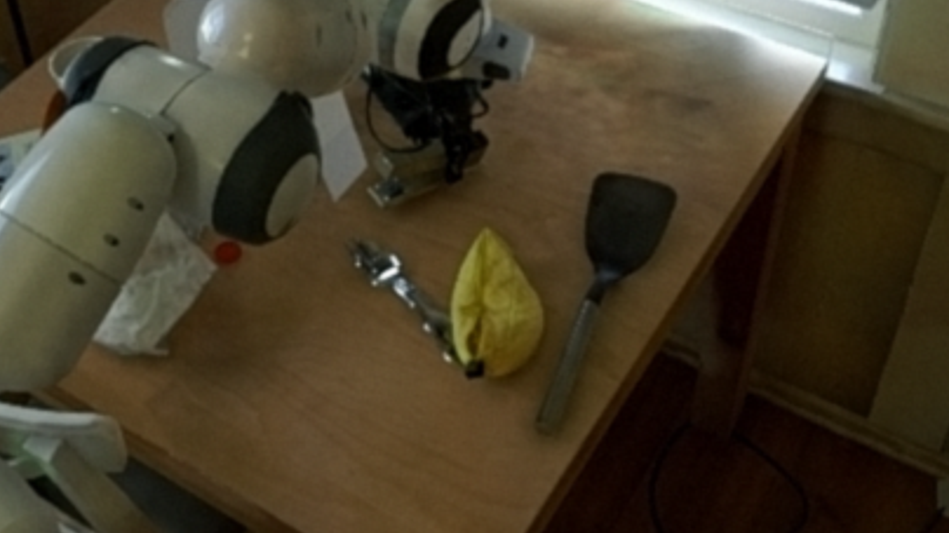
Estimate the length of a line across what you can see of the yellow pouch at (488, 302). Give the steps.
Real size ≈ 9.1 cm
Edge pixels: (451, 306), (537, 298)
Apparent size = √((537 - 451)² + (306 - 298)²) = 86 px
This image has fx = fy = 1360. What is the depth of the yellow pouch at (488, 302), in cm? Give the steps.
Depth = focal length × real size / apparent size = 1360 × 9.1 / 86 = 143.9 cm
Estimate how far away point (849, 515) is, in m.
2.042
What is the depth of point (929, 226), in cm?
183.3
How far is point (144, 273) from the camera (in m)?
1.416
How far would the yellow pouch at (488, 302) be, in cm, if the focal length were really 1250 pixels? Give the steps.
Depth = focal length × real size / apparent size = 1250 × 9.1 / 86 = 132.3 cm
